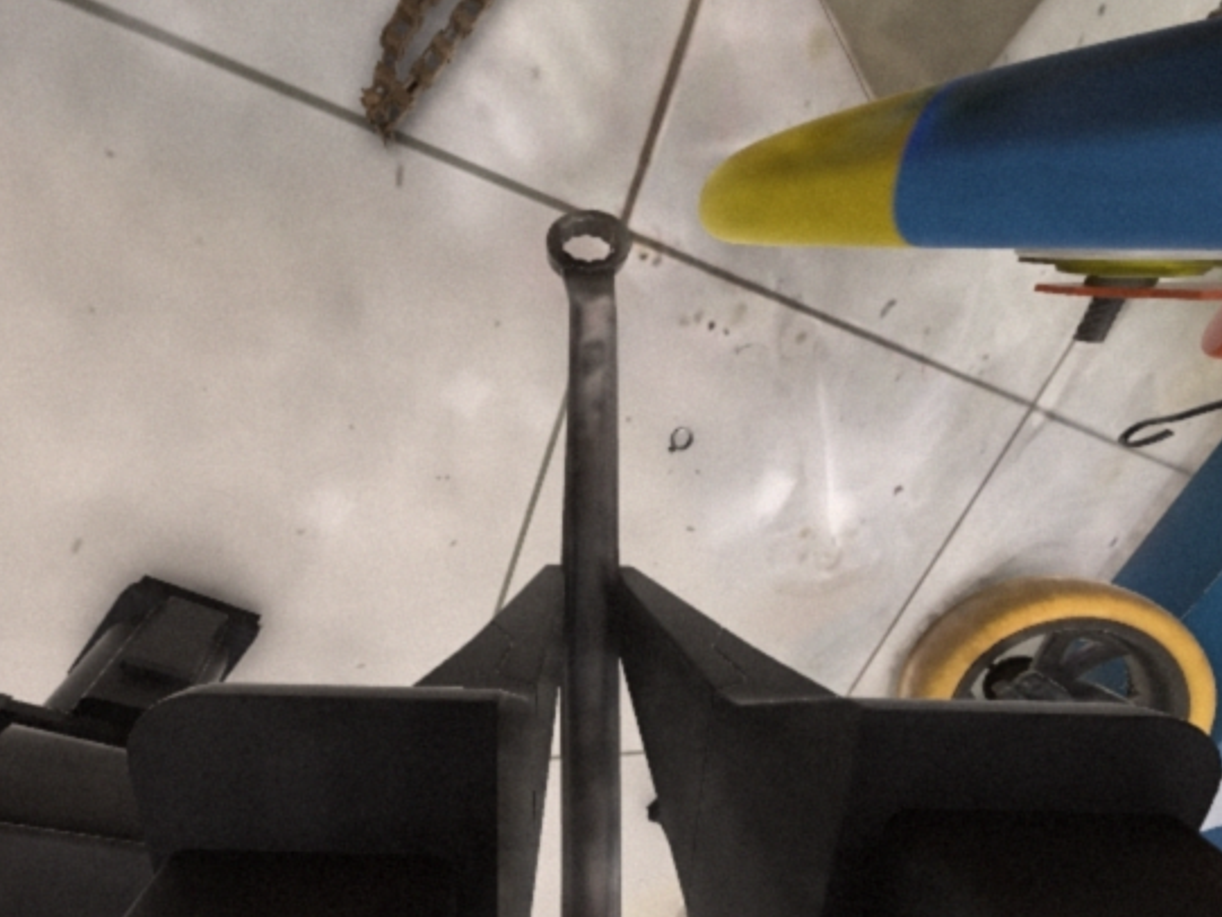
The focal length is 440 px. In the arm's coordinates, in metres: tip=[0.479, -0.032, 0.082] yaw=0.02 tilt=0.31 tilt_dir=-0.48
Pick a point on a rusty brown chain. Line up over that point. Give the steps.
Rusty brown chain: at (396, 46)
Going straight down, the gripper lands at: (491, 411)
Gap right in the image ~ -0.034 m
Gap up in the image ~ 0.154 m
Image right, in the arm's axes = (cos(yaw), sin(yaw)) = (cos(0.02), sin(0.02)) = (1.000, 0.020)
Image up, in the arm's axes = (-sin(yaw), cos(yaw)) = (-0.020, 1.000)
Move = gap right * image right + gap up * image up = -0.034 * (1.000, 0.020) + 0.154 * (-0.020, 1.000) = (-0.037, 0.153) m
New position = tip + move = (0.479, -0.032) + (-0.037, 0.153) = (0.442, 0.121) m
Distance to move = sqrt((-0.037)**2 + 0.153**2) = 0.157 m
Lined up before moving (within 0.02 m)? 0.157 >= 0.02, so no
